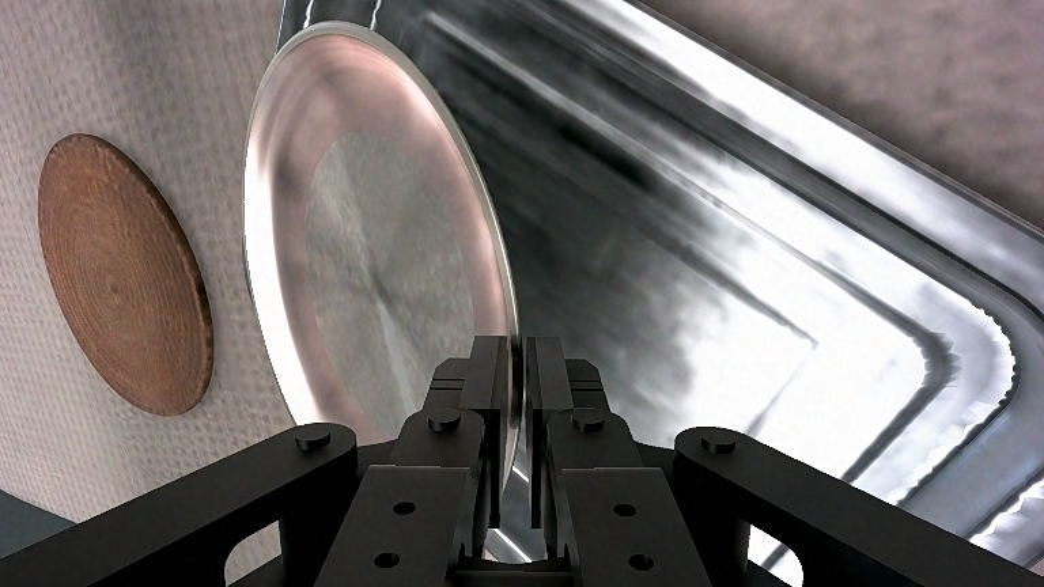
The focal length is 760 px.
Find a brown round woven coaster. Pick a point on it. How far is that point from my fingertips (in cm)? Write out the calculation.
Where the fingertips would meet: at (516, 393), depth ≈ 15.2 cm
Brown round woven coaster: at (84, 188), depth ≈ 39.1 cm
Forward = object depth - fingertip depth = 39.1 - 15.2 = 23.9 cm
Right of the fingertips ≈ -22.5 cm
Down from the fingertips ≈ -7.5 cm
Total distance = √(forward² + right² + down²) = √(23.9² + (-22.5)² + (-7.5)²) = 33.7 cm
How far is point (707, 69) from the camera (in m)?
0.18
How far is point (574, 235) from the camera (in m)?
0.23
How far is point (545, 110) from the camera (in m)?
0.22
